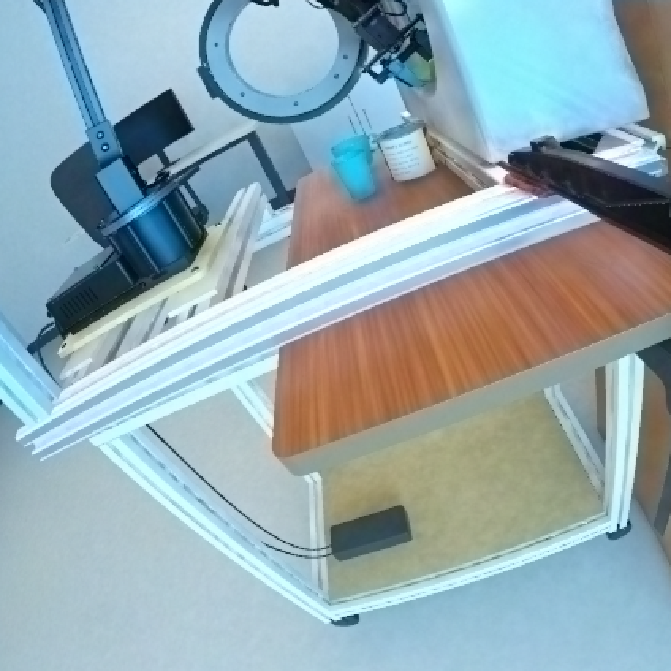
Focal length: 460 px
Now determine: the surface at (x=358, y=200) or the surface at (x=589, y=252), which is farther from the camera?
The surface at (x=358, y=200).
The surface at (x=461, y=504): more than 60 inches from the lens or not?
Nope.
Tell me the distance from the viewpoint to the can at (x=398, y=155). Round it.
20 inches.
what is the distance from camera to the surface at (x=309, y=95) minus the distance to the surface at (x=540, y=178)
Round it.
13 inches.
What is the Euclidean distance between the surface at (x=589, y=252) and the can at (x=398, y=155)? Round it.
11 inches.
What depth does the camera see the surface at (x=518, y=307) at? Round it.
10 inches.
